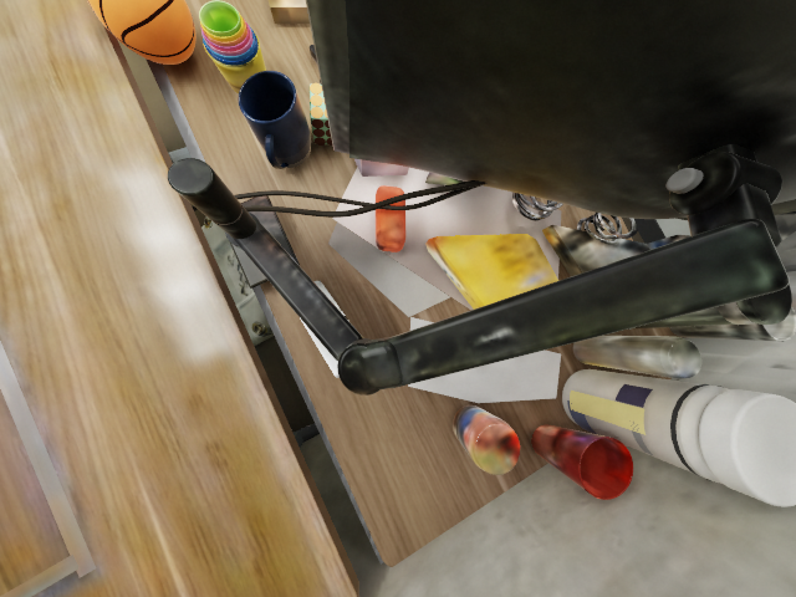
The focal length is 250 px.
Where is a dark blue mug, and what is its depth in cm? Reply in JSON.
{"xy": [287, 139], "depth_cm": 37.2}
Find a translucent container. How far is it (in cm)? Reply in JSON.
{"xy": [648, 353], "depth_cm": 34.5}
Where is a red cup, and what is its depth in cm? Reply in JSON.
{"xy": [608, 473], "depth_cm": 36.5}
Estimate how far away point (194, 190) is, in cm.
21.7
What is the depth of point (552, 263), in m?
0.488
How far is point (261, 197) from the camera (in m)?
0.399
